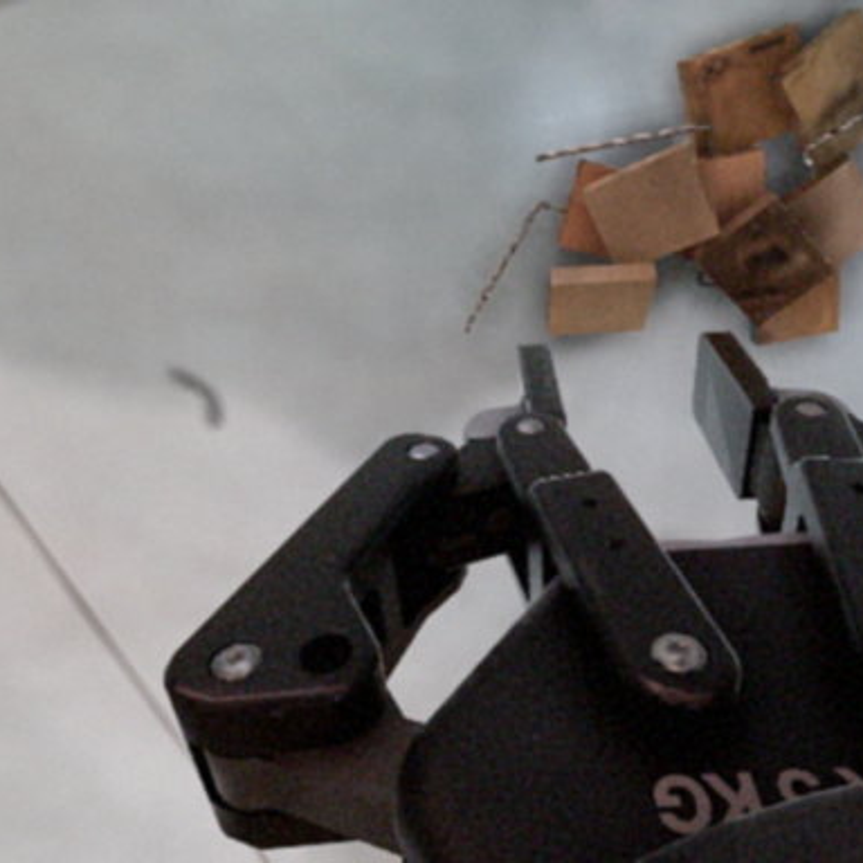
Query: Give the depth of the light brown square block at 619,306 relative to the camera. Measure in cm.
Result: 20.3 cm
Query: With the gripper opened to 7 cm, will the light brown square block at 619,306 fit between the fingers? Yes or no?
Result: Yes
